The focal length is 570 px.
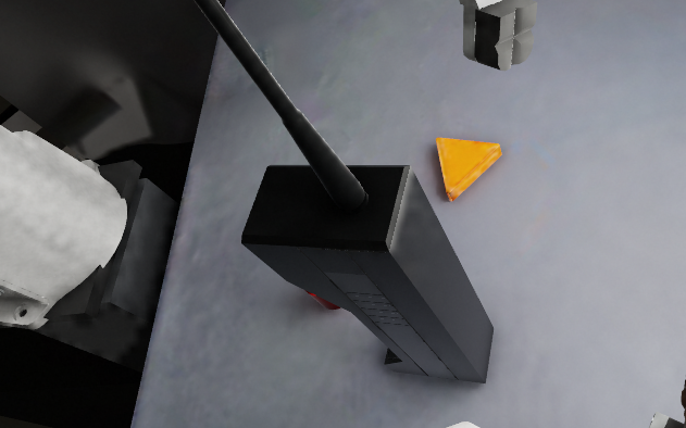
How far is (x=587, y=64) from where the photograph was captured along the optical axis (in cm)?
48.3

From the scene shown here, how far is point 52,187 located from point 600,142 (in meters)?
0.47

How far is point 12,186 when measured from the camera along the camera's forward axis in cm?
51.4

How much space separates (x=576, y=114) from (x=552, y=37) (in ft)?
0.31

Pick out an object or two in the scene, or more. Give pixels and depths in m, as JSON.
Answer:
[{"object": "orange triangle block", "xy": [457, 162], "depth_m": 0.468}, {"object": "black handheld electronics", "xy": [401, 254], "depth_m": 0.233}]

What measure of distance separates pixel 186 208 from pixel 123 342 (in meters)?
0.19

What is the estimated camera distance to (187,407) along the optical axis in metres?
0.47

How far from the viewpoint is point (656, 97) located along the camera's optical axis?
1.440 feet

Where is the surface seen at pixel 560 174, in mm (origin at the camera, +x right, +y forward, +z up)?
(174, 438, 32)

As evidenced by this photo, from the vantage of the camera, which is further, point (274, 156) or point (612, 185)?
point (274, 156)

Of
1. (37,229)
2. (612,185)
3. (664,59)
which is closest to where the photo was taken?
(612,185)

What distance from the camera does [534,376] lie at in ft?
1.21

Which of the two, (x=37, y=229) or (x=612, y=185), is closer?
(x=612, y=185)

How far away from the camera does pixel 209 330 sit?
1.633ft

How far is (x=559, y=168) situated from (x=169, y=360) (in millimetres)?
361

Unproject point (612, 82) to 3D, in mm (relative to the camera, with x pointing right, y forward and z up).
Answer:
(229, 463, 113)

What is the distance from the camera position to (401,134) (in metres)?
0.53

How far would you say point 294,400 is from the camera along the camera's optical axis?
432 mm
